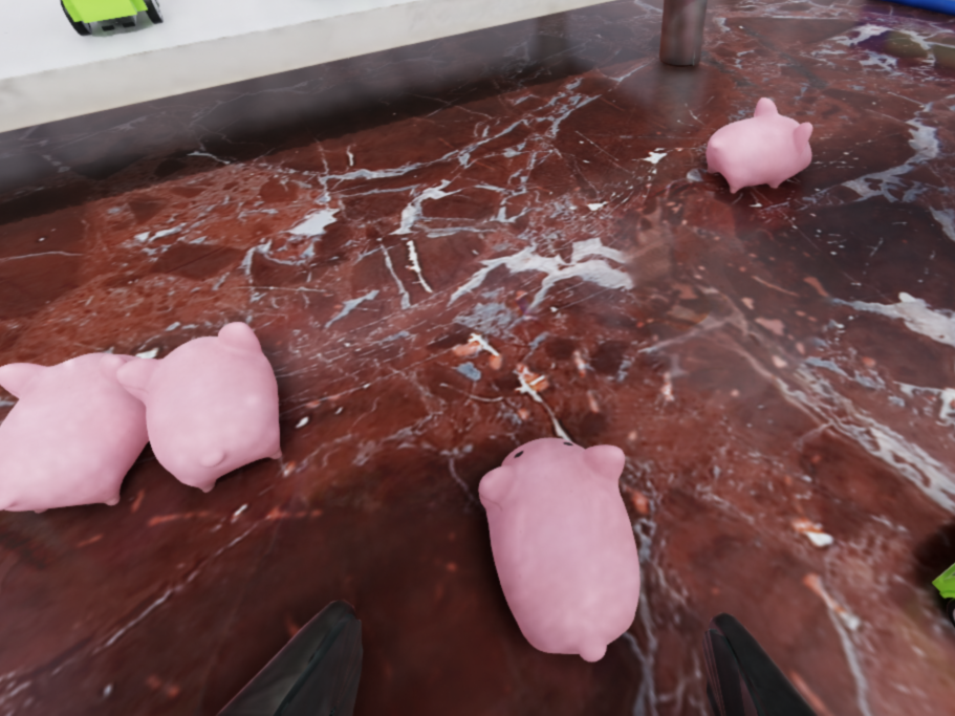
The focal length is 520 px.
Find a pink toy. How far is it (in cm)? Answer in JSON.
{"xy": [570, 595], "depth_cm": 9.6}
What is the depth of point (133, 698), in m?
0.107
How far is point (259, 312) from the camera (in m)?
0.184
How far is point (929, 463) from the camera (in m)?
0.137
